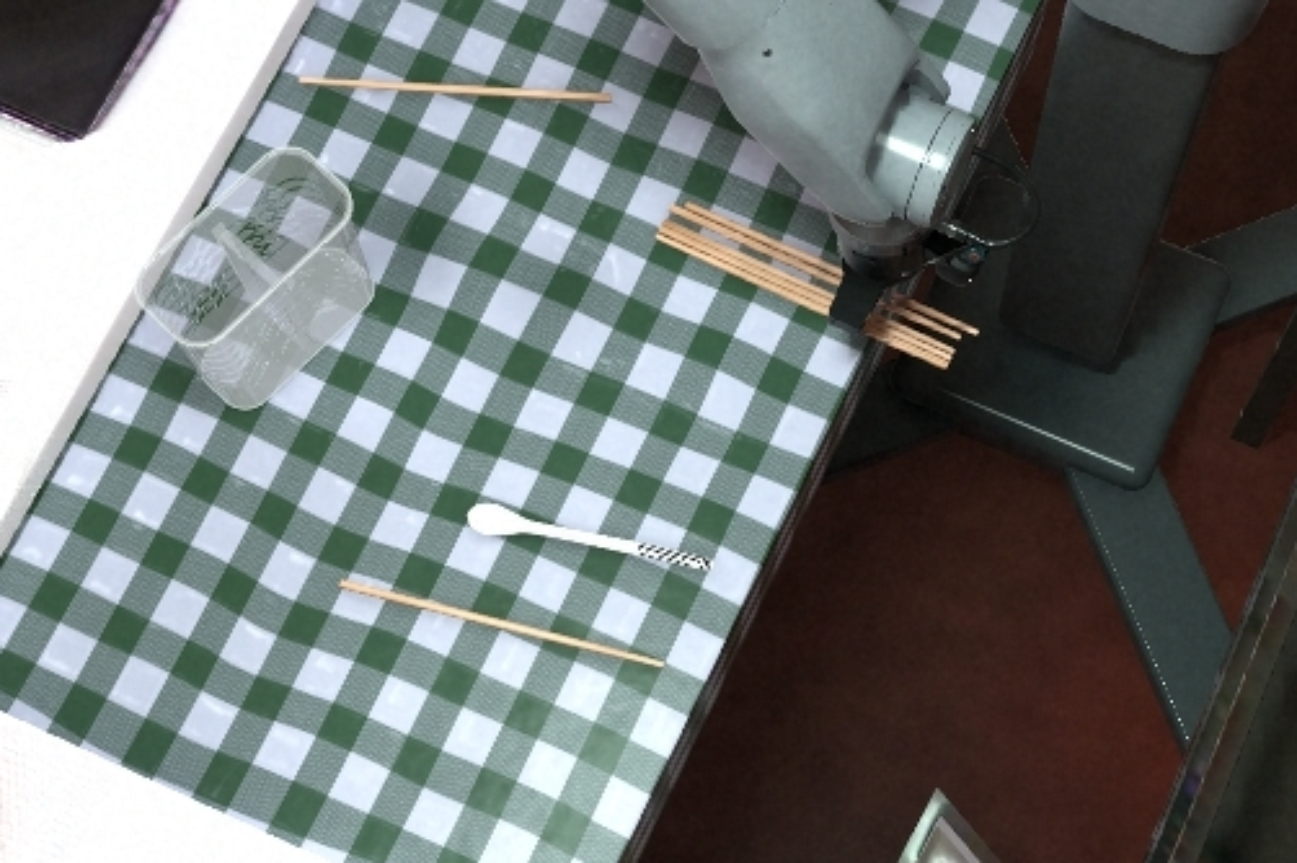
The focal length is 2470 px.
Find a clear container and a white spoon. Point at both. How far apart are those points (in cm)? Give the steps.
Clear container: pixel (282, 342), depth ≈ 177.6 cm
White spoon: pixel (492, 523), depth ≈ 179.6 cm
Difference in the image plane ≈ 19.7 cm
Depth difference = 179.6 − 177.6 = 2.0 cm
Distance = √(difference in the image plane² + depth difference²) = √(19.7² + 2.0²) = 19.8 cm
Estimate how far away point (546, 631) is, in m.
1.770
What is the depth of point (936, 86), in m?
1.586
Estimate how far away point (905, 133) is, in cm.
156.8
